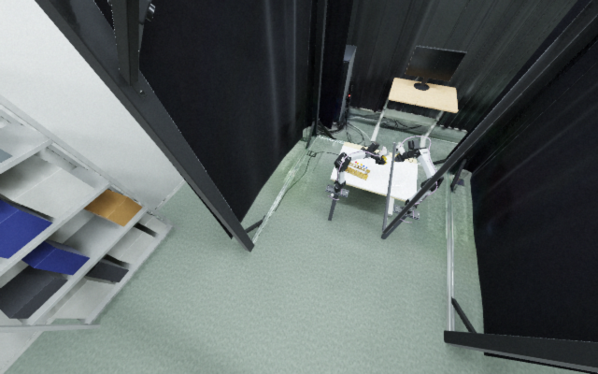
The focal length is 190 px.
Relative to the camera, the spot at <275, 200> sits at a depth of 238 cm.
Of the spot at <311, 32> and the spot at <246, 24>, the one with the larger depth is the spot at <311, 32>.
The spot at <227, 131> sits 132 cm from the camera.
